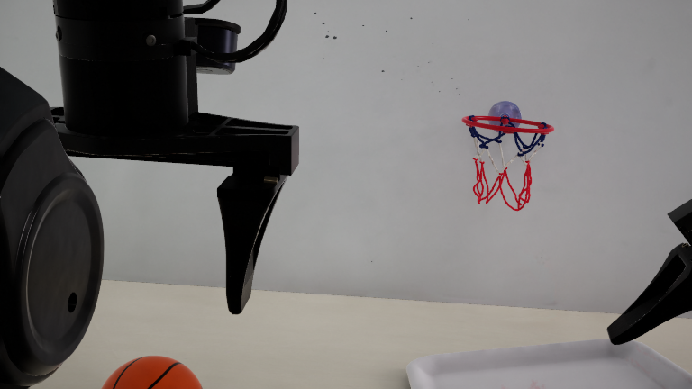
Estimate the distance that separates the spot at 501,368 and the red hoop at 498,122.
Estimated: 394 millimetres.

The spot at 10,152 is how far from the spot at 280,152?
That's roughly 179 millimetres.

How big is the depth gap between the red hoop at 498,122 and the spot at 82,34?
600 millimetres, approximately.

